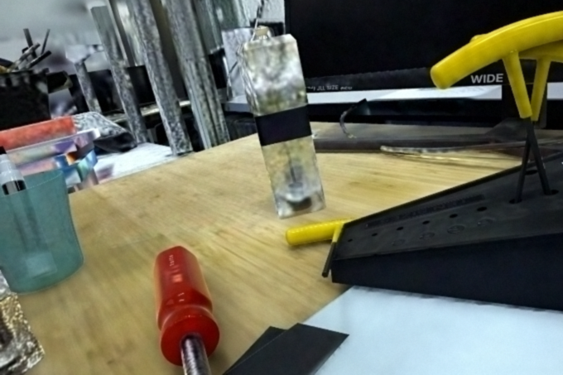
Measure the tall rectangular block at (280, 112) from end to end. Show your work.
Real size ~ 15.1 cm
Endpoints: (263, 39), (305, 213)
Apparent size = sqrt((305 - 263)**2 + (213 - 39)**2) = 179 px
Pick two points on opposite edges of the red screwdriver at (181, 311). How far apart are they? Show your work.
Real size ~ 2.9 cm
Endpoints: (156, 316), (212, 307)
Apparent size = sqrt((212 - 156)**2 + (316 - 307)**2) = 57 px
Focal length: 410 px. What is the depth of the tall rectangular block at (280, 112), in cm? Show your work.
Depth = focal length * real size / apparent size = 410 * 15.1 / 179 = 34.6 cm
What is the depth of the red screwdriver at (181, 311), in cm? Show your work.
Depth = focal length * real size / apparent size = 410 * 2.9 / 57 = 20.9 cm
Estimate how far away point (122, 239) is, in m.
0.399
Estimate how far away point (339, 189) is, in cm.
41.8
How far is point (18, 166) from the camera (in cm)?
67.7
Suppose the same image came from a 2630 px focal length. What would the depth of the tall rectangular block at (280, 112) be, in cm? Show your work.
Depth = focal length * real size / apparent size = 2630 * 15.1 / 179 = 221.9 cm
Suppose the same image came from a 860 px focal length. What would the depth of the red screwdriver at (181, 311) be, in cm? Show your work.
Depth = focal length * real size / apparent size = 860 * 2.9 / 57 = 43.8 cm
